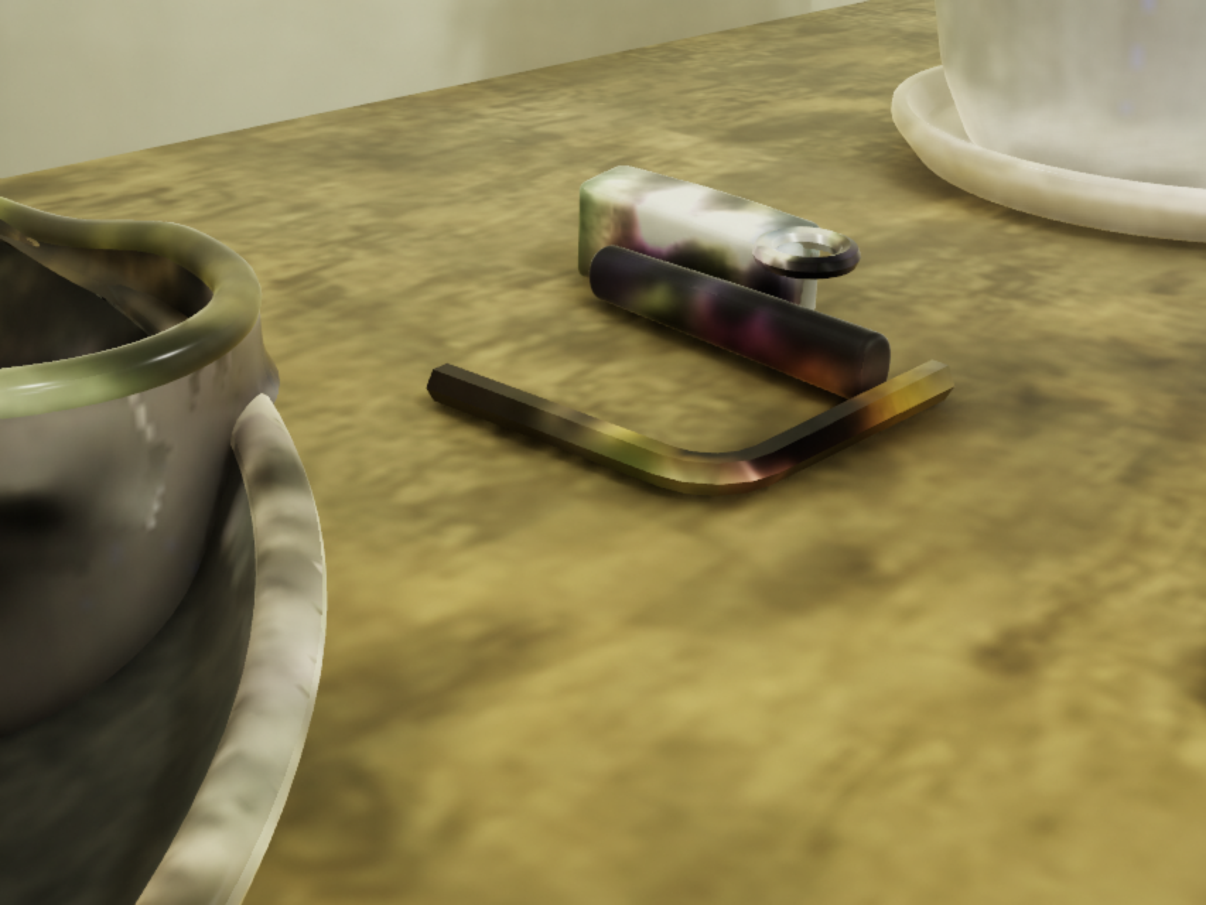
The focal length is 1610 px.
Question: How wide do my fingers need to spread to hold the dark cylindrical rod in centimetres? Reply in plain English.
Answer: Probably around 1.3cm.

Question: how far the hex key at pixel [750, 468] from the dark cylindrical rod at pixel [750, 317]
(Unit: centimetres) Reply in plain English.
Answer: Roughly 5.5cm.

Question: Along the viewing direction, how far away is the hex key in centimetres? Reply in plain English.
Answer: The camera is 25.5cm from the hex key.

Question: What depth does the camera see the dark cylindrical rod at in centimetres? Reply in plain English.
Answer: The dark cylindrical rod sits about 30.2cm away.

